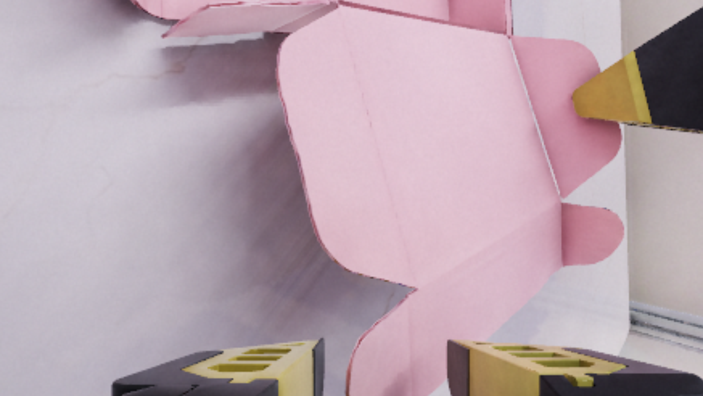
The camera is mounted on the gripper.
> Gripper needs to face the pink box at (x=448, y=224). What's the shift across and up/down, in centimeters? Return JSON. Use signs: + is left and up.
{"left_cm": -2.5, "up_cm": 3.3}
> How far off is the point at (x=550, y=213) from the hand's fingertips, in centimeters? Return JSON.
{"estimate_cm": 14.2}
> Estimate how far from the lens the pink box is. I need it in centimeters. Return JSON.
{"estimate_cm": 15.6}
